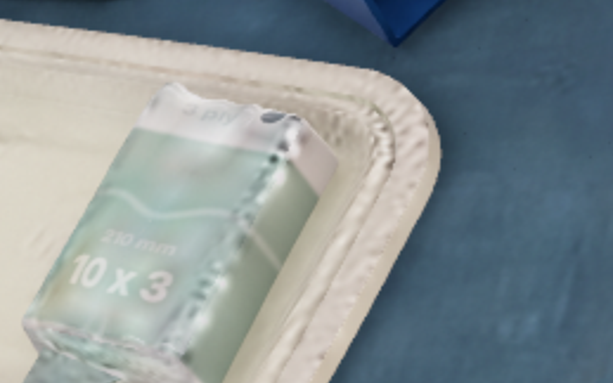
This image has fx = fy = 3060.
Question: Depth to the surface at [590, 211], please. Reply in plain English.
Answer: Around 0.708 metres.

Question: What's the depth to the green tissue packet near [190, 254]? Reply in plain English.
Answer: The green tissue packet near [190, 254] sits about 0.720 metres away.

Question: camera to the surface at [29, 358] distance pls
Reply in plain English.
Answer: 0.754 metres from the camera.

